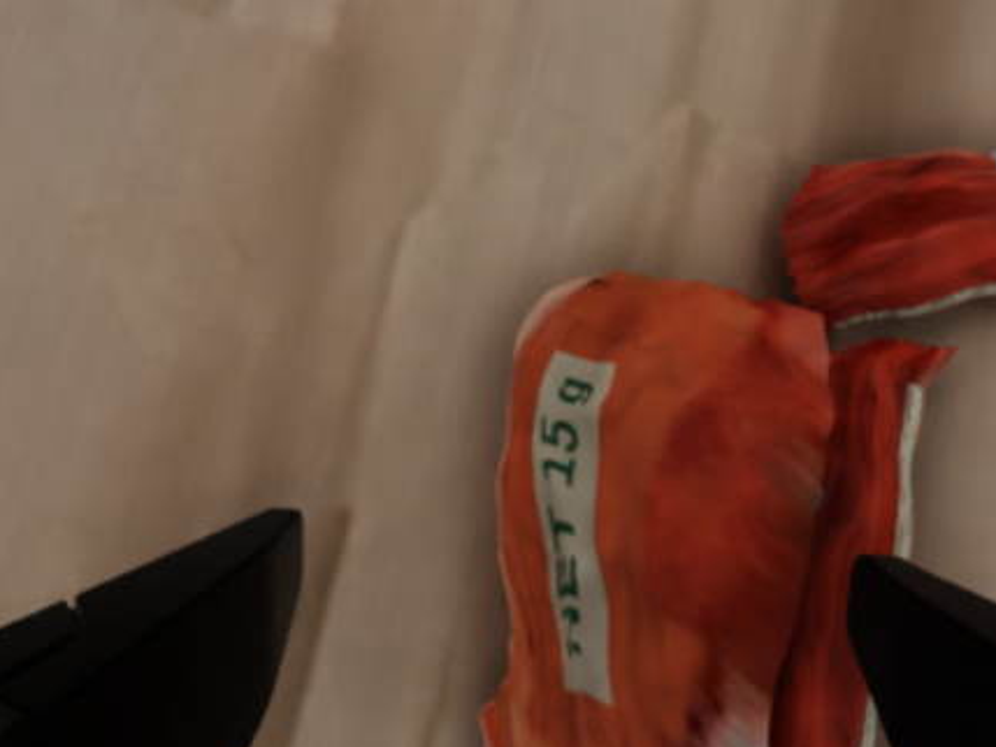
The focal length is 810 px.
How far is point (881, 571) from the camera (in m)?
0.091
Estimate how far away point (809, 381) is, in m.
0.105
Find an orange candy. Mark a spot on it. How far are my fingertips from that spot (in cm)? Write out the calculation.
Where the fingertips would meet: at (561, 561), depth ~ 10.3 cm
Orange candy: at (653, 520), depth ~ 9.9 cm
Ahead = object depth - fingertip depth = 9.9 - 10.3 = -0.4 cm
Right of the fingertips ~ 1.1 cm
Down from the fingertips ~ -0.7 cm
Total distance = sqrt(ahead**2 + right**2 + down**2) = sqrt((-0.4)**2 + 1.1**2 + (-0.7)**2) = 1.4 cm
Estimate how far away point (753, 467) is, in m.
0.101
